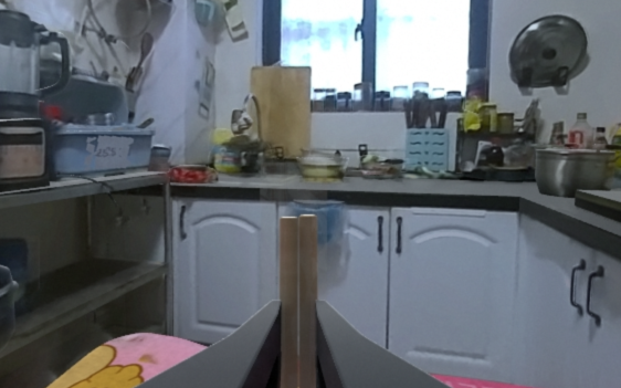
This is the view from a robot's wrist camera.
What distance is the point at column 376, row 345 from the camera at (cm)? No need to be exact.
7 centimeters
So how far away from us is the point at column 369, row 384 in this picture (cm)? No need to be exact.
5 centimeters
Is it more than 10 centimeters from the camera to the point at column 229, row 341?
no
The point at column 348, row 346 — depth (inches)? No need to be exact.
3 inches
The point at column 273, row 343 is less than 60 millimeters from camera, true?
no
